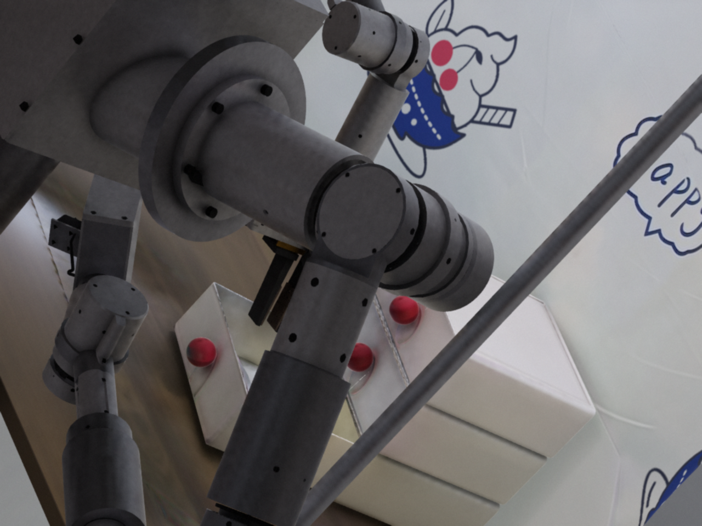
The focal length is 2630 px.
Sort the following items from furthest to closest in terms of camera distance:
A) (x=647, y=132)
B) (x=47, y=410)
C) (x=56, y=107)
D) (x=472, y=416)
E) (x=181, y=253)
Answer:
(x=181, y=253)
(x=472, y=416)
(x=47, y=410)
(x=56, y=107)
(x=647, y=132)

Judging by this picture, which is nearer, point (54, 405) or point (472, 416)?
point (54, 405)

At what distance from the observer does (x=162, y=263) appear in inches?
110.05

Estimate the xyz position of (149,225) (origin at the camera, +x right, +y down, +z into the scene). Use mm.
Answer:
(-218, -41, 2841)

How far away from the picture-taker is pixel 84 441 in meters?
1.98

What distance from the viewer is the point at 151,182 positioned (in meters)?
1.99

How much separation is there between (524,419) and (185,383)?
1.124 ft

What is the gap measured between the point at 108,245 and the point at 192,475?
14.28 inches

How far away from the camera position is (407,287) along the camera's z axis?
1.91 metres

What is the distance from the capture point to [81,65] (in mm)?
2044

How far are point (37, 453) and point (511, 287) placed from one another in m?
0.61

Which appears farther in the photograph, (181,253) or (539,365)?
(181,253)

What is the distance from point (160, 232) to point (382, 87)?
0.40m

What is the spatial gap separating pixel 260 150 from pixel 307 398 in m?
0.23

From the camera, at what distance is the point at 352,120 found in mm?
2566

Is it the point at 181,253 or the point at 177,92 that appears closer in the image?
the point at 177,92

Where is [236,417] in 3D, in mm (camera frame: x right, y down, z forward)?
(-111, 150, 2547)

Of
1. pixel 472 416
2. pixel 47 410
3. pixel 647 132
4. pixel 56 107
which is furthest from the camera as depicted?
pixel 472 416

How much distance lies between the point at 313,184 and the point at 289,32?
0.21m

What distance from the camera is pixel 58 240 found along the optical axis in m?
2.32

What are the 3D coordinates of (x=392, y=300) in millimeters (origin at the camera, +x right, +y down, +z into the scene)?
(42, 38, 2674)

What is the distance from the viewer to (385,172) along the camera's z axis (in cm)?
187.5

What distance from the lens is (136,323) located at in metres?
2.09
